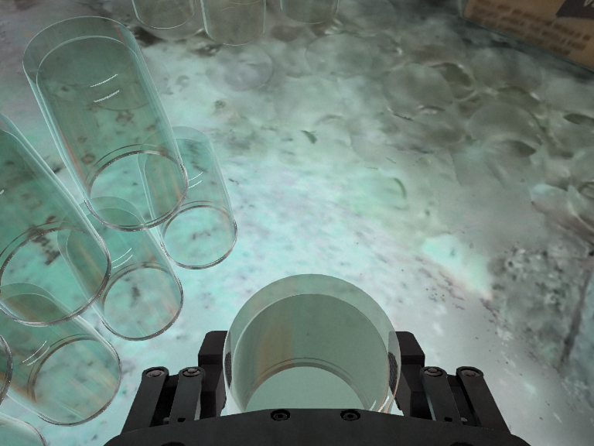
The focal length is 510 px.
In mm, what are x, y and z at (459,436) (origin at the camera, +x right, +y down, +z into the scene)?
(35, 46, 110)

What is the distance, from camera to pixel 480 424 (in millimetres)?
121

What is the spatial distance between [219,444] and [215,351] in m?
0.05

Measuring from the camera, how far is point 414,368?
0.15 m

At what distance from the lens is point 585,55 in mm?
552

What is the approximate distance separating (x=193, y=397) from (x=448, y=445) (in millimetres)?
63

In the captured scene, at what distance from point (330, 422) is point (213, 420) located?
2.7cm

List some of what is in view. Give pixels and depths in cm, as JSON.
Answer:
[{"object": "glass", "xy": [76, 83], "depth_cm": 22.6}]

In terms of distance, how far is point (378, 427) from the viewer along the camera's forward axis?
0.371 feet

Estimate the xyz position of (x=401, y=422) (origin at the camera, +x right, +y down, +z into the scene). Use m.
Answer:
(0.024, 0.045, 0.115)

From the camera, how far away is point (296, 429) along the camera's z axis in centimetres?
11.3

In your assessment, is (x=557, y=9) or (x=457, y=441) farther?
(x=557, y=9)

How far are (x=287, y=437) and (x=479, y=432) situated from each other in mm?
42

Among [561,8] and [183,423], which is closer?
[183,423]

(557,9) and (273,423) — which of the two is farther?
(557,9)

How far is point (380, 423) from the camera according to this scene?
0.12 metres

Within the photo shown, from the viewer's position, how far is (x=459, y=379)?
14.3 cm

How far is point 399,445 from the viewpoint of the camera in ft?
0.35
